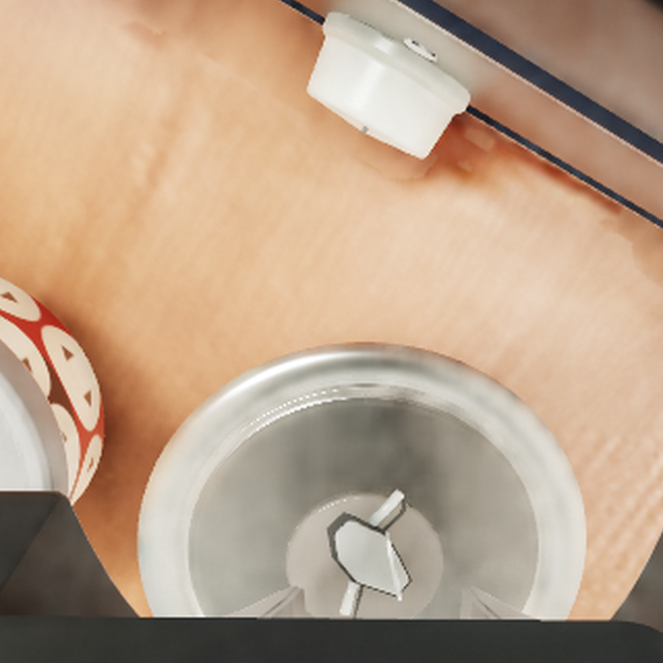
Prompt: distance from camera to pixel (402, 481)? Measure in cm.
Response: 15.9

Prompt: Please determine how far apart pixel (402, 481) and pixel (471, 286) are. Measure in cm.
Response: 4.5

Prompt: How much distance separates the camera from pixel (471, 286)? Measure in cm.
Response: 15.1

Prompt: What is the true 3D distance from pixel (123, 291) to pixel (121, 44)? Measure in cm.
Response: 4.6

